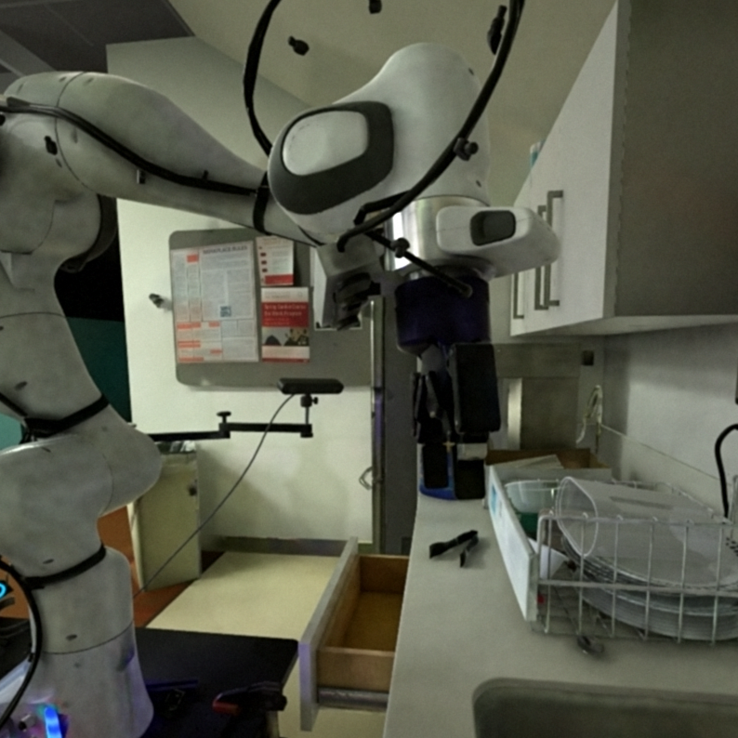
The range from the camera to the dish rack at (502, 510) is 0.913 meters.
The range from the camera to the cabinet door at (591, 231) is 0.834 meters.
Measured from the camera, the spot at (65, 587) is 0.538 meters away.
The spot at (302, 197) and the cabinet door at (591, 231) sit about 0.621 meters from each other.
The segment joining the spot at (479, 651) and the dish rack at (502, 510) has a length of 0.310 meters.
